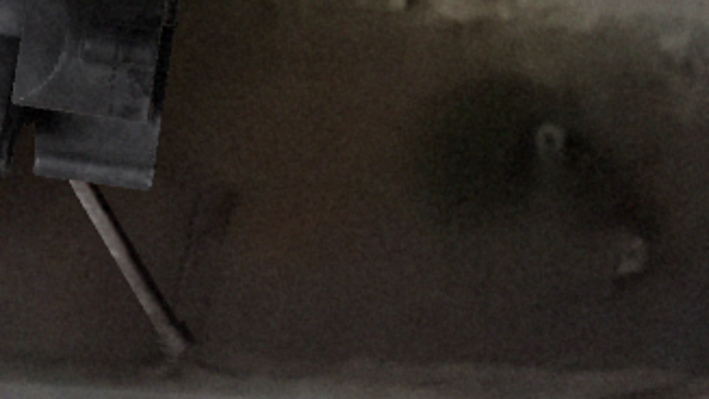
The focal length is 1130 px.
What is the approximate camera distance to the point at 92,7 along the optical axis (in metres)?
0.390

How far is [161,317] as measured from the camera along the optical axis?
480 millimetres

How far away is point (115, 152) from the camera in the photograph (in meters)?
0.472

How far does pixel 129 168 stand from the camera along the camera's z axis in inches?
18.97

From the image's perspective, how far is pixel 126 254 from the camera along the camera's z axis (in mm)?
489

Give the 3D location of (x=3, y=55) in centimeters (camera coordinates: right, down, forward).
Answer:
(-13.5, -5.5, 42.8)

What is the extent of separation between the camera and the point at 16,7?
1.412 feet

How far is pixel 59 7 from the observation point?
390mm

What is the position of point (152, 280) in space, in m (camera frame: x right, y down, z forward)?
(-0.088, 0.035, 0.488)

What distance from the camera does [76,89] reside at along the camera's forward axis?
15.52 inches

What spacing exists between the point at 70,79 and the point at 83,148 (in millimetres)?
83

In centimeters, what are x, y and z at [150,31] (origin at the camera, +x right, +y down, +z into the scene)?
(-7.2, -5.8, 38.8)

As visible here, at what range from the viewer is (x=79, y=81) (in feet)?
1.285
